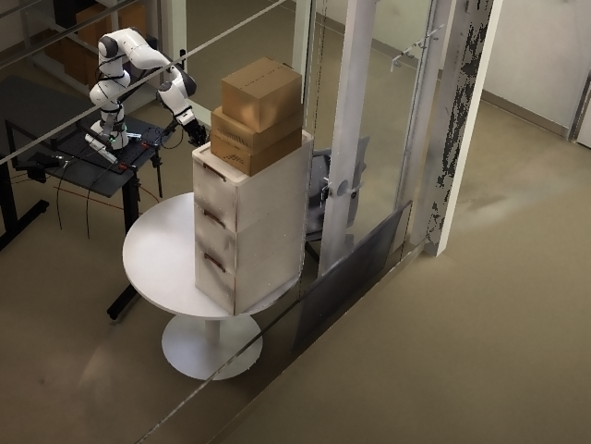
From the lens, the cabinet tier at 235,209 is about 4.08 meters away.
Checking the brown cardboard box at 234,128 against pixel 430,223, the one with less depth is the brown cardboard box at 234,128.
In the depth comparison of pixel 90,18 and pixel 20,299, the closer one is pixel 90,18.
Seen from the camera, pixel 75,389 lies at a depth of 5.05 meters.
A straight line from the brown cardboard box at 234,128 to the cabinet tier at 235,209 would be 0.36 meters long.
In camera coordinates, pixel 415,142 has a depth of 5.40 meters.
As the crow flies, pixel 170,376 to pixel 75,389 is 0.50 meters.
